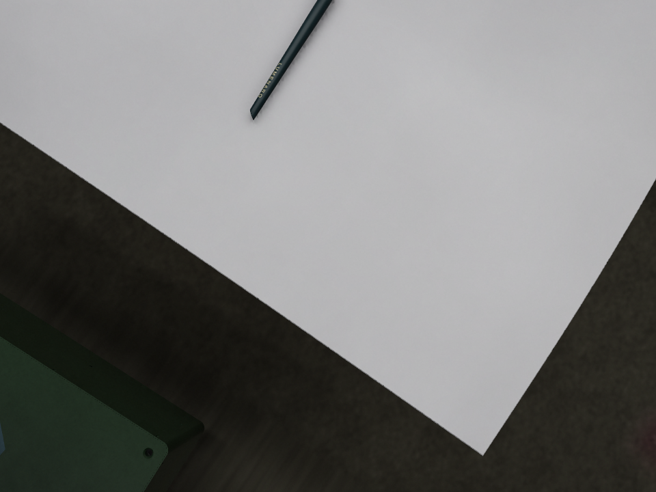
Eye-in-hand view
Operator: Depth of point x=283, y=46 from the viewer? No need to be exact.
Robot: 14 inches
Operator: What depth does the camera see point x=301, y=232 at? No need to be exact.
Robot: 14 inches
Operator: Quick one: depth of point x=366, y=190? No need to be exact.
Robot: 14 inches
Operator: Does point x=111, y=174 lie beyond 32 inches of the camera?
Robot: No
Operator: Judging from the image, how far is point x=366, y=190 from point x=301, y=232? No need to be exact.
Robot: 2 inches
Operator: Estimate depth: point x=435, y=417. No need to be exact.
Robot: 13 inches
Operator: If you measured straight from point x=283, y=46 to point x=435, y=417 with a ruler, what would you get? No need to be exact.
Robot: 9 inches
Operator: At what distance from the camera does point x=270, y=92 appear? No need to be exact.
Robot: 14 inches
